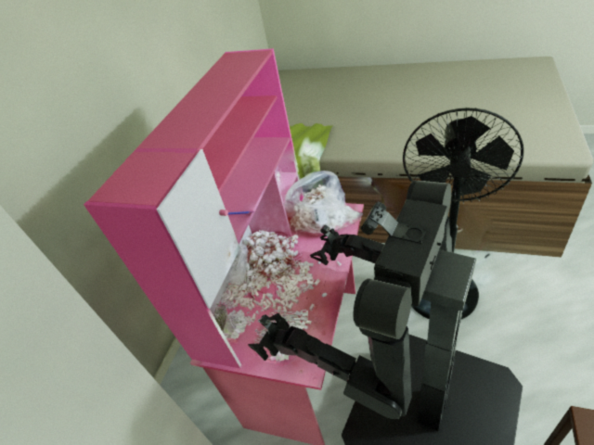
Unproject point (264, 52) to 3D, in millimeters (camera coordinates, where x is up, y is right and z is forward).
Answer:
(632, -119, 1506)

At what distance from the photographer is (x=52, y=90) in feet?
4.878

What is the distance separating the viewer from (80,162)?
1.626m

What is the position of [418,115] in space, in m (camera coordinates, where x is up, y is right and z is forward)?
(0.672, 0.759, 2.543)

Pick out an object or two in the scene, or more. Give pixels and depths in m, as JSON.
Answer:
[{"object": "cupboard door", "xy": [214, 234], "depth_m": 1.164}, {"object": "large clear bag", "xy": [336, 204], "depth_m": 1.761}]

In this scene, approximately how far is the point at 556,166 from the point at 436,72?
122.5 centimetres

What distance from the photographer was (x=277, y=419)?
68.75 inches

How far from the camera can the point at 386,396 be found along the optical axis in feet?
3.688

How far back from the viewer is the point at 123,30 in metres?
1.805

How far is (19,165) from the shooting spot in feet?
4.552

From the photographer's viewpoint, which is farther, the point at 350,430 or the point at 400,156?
the point at 400,156

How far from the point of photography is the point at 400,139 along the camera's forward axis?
238.5 cm

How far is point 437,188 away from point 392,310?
1.395 ft

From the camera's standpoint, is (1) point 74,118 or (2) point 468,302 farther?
(2) point 468,302

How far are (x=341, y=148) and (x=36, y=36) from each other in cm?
155.6

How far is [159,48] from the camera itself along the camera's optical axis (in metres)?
2.041

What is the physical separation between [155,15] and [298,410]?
6.364 ft

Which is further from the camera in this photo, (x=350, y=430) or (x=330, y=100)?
(x=330, y=100)
